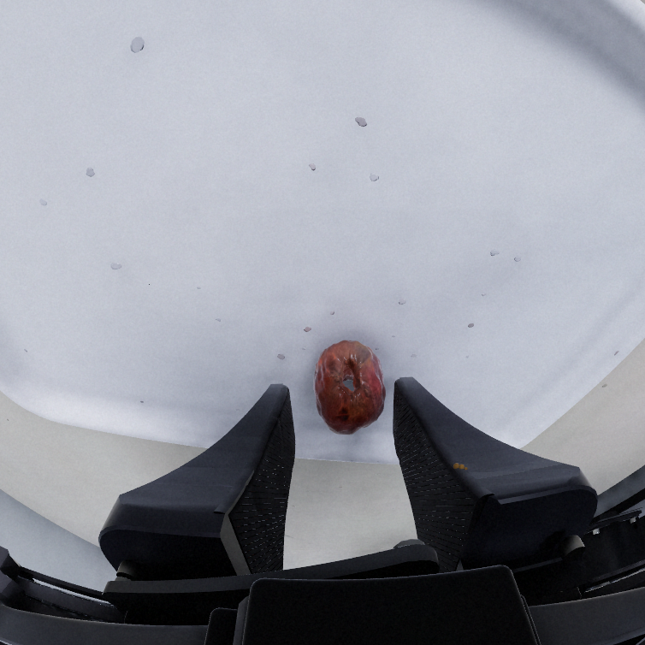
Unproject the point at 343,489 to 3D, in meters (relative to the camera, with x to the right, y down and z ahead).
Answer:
(0.014, 0.110, 0.233)

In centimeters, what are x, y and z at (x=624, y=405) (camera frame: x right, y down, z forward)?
(17.6, 4.4, 16.8)

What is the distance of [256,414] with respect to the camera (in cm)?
9.5

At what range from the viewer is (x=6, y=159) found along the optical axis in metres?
0.068

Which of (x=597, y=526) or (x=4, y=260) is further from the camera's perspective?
(x=597, y=526)

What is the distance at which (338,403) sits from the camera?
0.105m

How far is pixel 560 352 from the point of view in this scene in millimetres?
127

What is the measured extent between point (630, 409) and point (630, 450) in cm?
9.6

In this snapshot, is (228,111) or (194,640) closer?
(194,640)

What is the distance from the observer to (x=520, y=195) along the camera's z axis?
82mm

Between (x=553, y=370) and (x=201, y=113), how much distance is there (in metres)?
0.151

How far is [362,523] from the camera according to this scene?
30.3 centimetres

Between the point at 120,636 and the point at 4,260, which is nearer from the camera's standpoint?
the point at 120,636

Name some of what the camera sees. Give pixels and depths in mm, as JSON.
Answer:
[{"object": "dark red date", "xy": [363, 364], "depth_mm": 108}]

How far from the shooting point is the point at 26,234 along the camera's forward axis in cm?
8.5

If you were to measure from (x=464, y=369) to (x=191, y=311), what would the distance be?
9.6 cm

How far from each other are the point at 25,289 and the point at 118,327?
0.121 feet

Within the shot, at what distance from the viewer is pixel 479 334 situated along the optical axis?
0.118 meters
